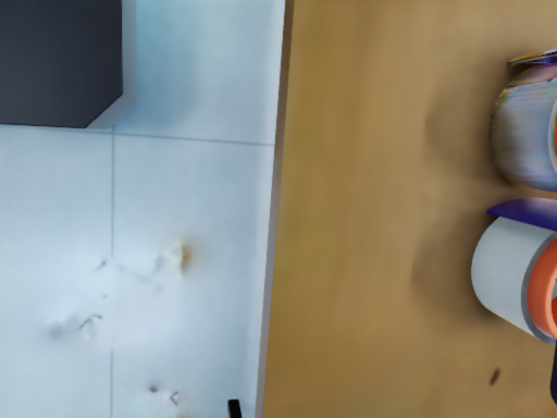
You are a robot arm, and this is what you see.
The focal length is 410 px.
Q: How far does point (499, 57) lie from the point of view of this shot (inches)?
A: The distance between the lens and point (499, 57) is 10.5 in.
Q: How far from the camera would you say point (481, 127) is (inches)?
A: Point (481, 127) lies at roughly 10.8 in from the camera.
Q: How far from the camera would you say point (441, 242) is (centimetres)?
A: Measured from the camera, point (441, 242) is 28.3 cm away.
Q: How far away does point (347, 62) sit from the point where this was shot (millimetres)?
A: The range from the camera to point (347, 62) is 245 mm.
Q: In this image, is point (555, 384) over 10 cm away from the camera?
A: No.
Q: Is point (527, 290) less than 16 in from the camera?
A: Yes.
